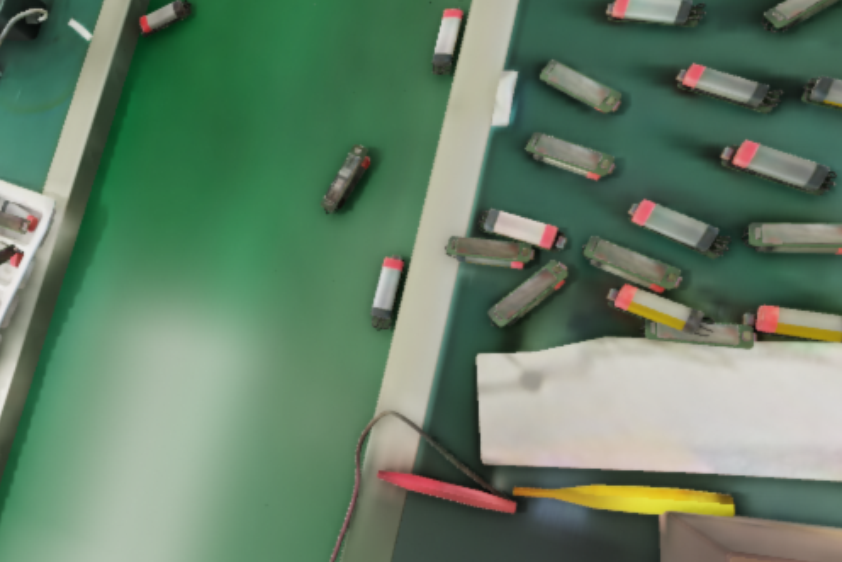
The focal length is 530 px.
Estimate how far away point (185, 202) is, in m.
0.58
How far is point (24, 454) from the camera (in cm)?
59.0
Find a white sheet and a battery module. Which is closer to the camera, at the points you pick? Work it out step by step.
White sheet: pixel (763, 423), depth ≈ 35.1 cm
Battery module: pixel (489, 248), depth ≈ 43.0 cm
Comparison: 35.1 < 43.0
Closer to the camera: white sheet
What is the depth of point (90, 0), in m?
0.65
